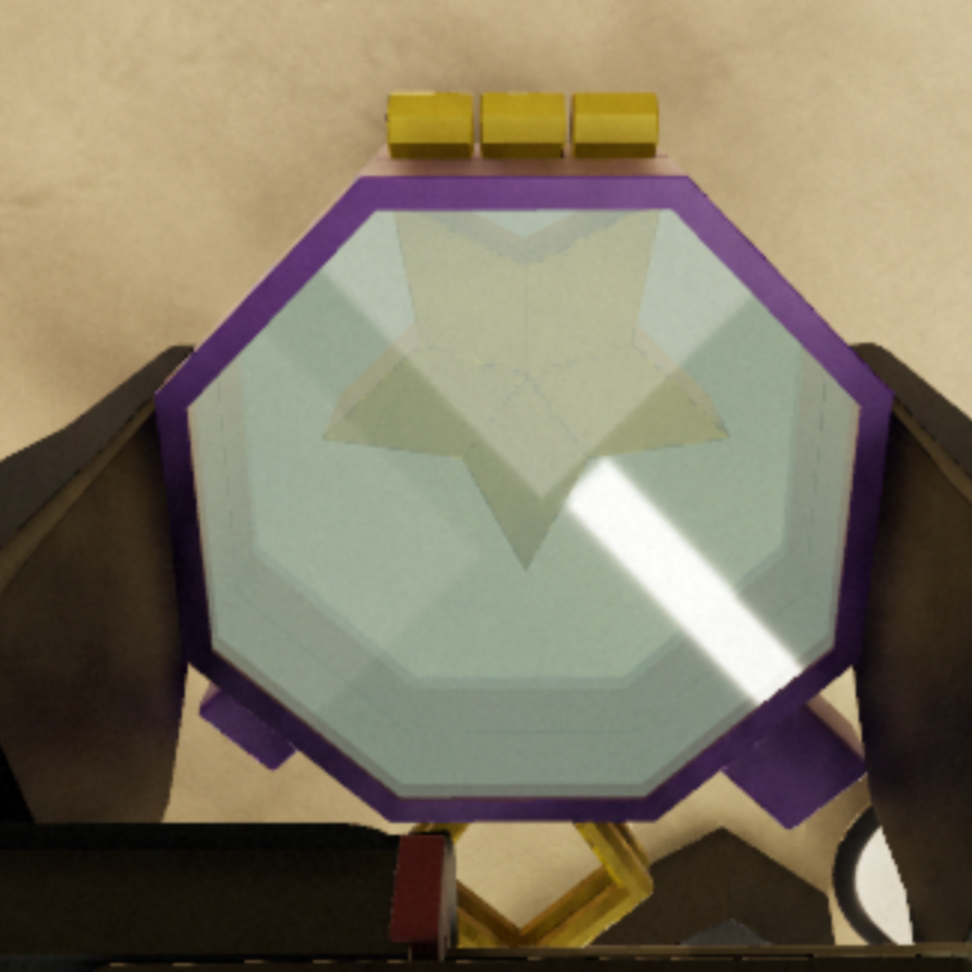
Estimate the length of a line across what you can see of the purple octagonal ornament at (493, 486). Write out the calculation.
Real span ≈ 8.0 cm
Edges: (295, 238), (722, 774)
Span in pixels = √((722 - 295)² + (774 - 238)²) = 685 px
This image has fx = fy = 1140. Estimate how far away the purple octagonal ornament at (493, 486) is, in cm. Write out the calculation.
Depth = focal length × real span / span in pixels = 1140 × 8.0 / 685 = 13.3 cm
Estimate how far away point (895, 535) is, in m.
0.121
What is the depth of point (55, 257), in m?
0.199
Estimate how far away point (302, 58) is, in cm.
17.5
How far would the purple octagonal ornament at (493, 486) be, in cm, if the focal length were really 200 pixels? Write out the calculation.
Depth = focal length × real span / span in pixels = 200 × 8.0 / 685 = 2.3 cm
